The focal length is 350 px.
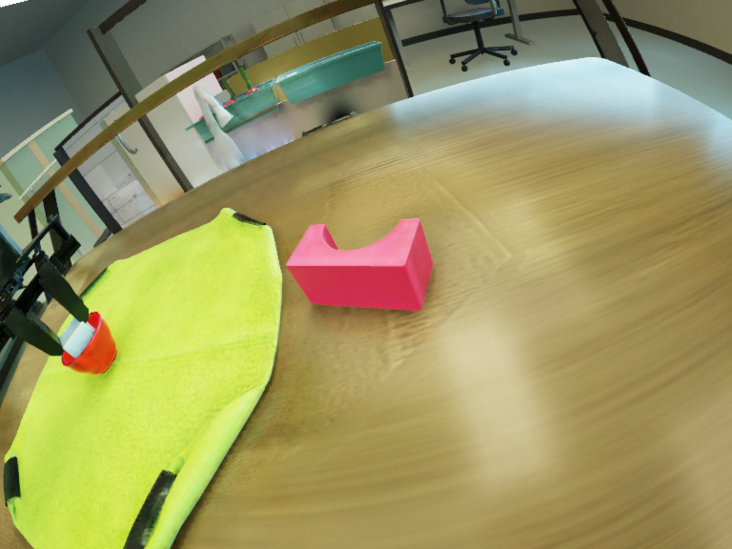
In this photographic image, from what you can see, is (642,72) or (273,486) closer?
(273,486)

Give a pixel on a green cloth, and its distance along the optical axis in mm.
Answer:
[172,432], 146 mm

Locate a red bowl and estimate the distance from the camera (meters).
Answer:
[104, 340], 0.191 meters

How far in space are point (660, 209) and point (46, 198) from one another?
0.73 meters

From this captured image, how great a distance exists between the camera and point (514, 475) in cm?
9.3

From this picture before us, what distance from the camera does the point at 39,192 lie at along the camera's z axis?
0.966ft

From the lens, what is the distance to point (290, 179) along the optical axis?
295 millimetres

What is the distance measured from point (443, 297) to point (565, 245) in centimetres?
6.5

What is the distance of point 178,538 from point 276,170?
304 millimetres

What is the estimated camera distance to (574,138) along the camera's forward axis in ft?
0.67

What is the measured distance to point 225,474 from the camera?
12.5 cm

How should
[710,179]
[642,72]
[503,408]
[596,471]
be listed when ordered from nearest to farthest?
[596,471], [503,408], [710,179], [642,72]

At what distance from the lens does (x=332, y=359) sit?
0.494ft

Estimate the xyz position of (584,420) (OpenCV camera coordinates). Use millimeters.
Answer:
(73, 49, 96)

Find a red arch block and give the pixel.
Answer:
(401, 275)

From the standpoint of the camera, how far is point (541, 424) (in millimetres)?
101

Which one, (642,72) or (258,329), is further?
(642,72)

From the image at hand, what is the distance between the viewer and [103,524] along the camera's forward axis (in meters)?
0.11

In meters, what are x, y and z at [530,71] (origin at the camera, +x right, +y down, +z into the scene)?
(0.180, -0.222, 0.314)

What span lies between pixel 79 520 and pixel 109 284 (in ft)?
0.79
